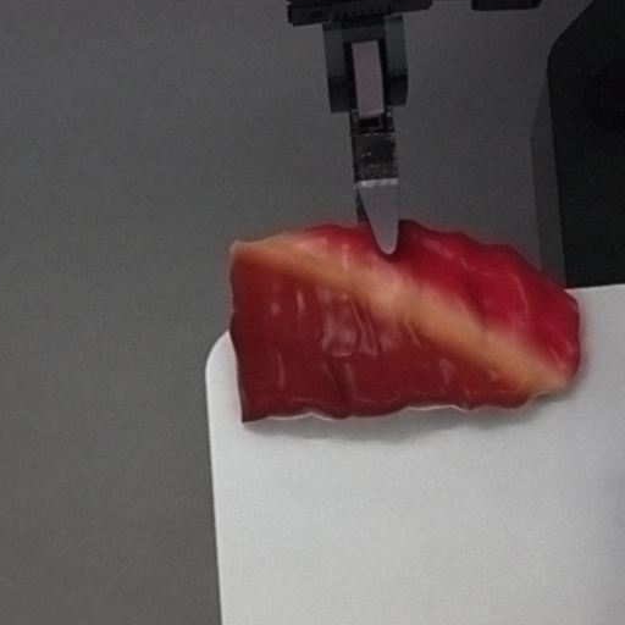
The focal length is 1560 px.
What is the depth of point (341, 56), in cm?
105.3
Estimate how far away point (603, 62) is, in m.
1.598
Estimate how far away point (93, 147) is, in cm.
199.1
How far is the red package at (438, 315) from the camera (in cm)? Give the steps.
Real size ≈ 24.0 cm
Endpoints: (229, 328), (578, 307)
Size in the image = sqrt((578 - 229)^2 + (328 - 307)^2) = 350 px
Distance = focal length * real size / size in the image = 1560 * 24.0 / 350 = 107.0 cm
